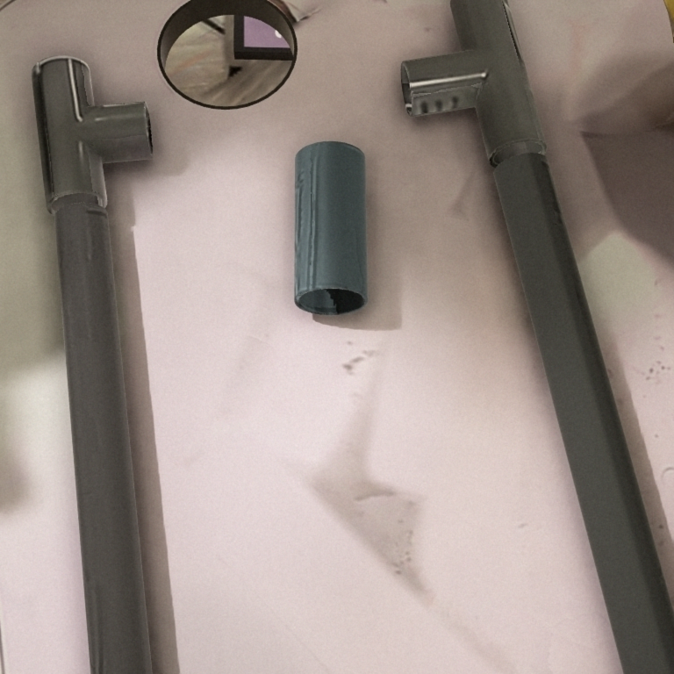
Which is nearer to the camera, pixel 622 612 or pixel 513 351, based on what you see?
pixel 622 612

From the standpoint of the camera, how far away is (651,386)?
618 mm

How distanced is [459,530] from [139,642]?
0.159 m

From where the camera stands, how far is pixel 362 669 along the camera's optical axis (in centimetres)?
56.7

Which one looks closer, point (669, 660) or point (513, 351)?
point (669, 660)

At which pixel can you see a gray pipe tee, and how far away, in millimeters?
[125,135], 636 millimeters

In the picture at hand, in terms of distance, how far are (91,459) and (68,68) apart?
0.702 feet

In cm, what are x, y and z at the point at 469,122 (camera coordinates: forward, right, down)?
(67.3, 7.2, -11.8)

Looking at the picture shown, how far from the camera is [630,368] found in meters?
0.622

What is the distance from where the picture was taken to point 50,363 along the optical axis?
0.620 metres

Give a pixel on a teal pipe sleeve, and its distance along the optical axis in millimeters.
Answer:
(332,180), 618 millimeters

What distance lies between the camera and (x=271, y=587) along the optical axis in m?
0.580

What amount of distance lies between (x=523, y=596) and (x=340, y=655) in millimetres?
91

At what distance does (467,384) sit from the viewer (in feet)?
2.027

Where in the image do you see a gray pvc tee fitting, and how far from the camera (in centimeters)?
(491,26), 65.8 centimeters

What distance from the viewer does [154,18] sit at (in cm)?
69.6

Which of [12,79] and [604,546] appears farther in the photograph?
[12,79]

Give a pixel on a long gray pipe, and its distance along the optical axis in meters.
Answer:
[601, 425], 0.580 meters

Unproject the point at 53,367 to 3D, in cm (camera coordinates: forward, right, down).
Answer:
(62.0, -14.3, 1.5)

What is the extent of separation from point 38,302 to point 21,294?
10 millimetres

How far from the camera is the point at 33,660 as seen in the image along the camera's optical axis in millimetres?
567
